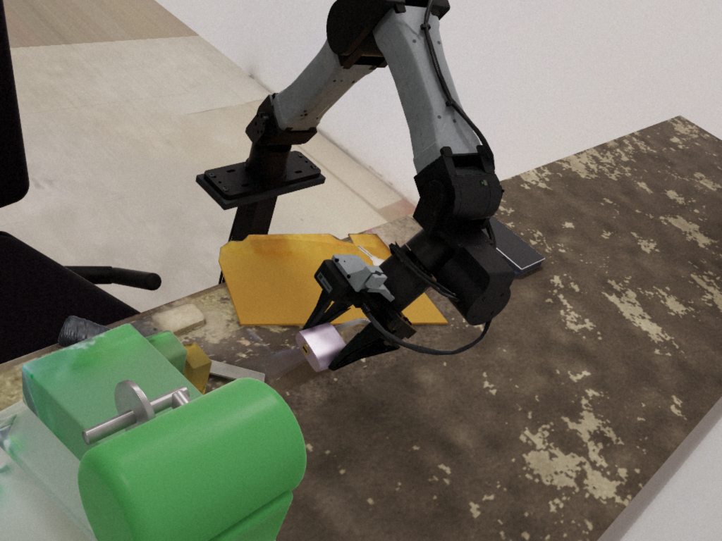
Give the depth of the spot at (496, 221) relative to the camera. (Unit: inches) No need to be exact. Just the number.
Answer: 49
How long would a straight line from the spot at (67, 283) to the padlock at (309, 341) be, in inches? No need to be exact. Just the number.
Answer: 30
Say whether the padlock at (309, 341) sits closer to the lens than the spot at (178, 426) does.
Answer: no
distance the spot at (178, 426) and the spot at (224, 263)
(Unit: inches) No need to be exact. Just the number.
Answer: 19
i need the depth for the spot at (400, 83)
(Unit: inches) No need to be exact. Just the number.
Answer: 30
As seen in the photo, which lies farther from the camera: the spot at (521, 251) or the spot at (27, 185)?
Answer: spot at (27, 185)
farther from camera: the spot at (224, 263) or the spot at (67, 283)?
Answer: spot at (67, 283)
